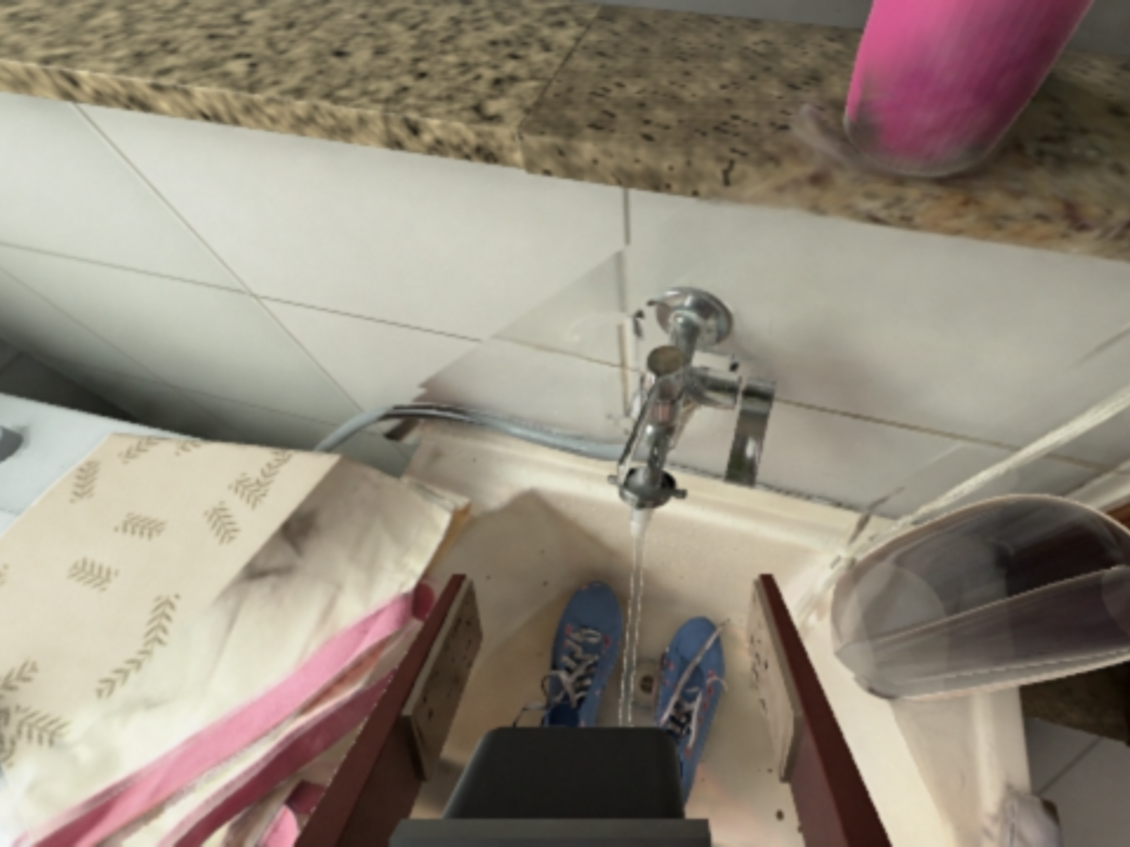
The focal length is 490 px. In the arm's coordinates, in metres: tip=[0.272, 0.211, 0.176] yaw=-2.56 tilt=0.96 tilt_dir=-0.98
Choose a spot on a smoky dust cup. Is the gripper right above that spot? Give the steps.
Smoky dust cup: at (1018, 610)
Going straight down, the gripper lands at: (631, 671)
Error right in the image ≈ 0.179 m
Error up in the image ≈ 0.016 m
Image right, in the arm's axes = (cos(yaw), sin(yaw)) = (cos(-2.56), sin(-2.56)) = (-0.836, -0.549)
Image up, in the arm's axes = (-sin(yaw), cos(yaw)) = (0.549, -0.836)
Move = error right * image right + error up * image up = 0.179 * (-0.836, -0.549) + 0.016 * (0.549, -0.836) = (-0.141, -0.112) m
New position = tip + move = (0.272, 0.211) + (-0.141, -0.112) = (0.131, 0.099) m
Length of the move = sqrt((-0.141)^2 + (-0.112)^2) = 0.180 m
Lined up (within 0.02 m)? 0.180 >= 0.02, so no
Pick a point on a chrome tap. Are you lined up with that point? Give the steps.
Chrome tap: at (688, 332)
Going straight down, the gripper lands at: (631, 671)
Error right in the image ≈ 0.036 m
Error up in the image ≈ 0.173 m
Image right, in the arm's axes = (cos(yaw), sin(yaw)) = (cos(-2.56), sin(-2.56)) = (-0.836, -0.549)
Image up, in the arm's axes = (-sin(yaw), cos(yaw)) = (0.549, -0.836)
Move = error right * image right + error up * image up = 0.036 * (-0.836, -0.549) + 0.173 * (0.549, -0.836) = (0.065, -0.164) m
New position = tip + move = (0.272, 0.211) + (0.065, -0.164) = (0.337, 0.047) m
Length of the move = sqrt(0.065^2 + (-0.164)^2) = 0.176 m
Lined up (within 0.02 m)? 0.176 >= 0.02, so no
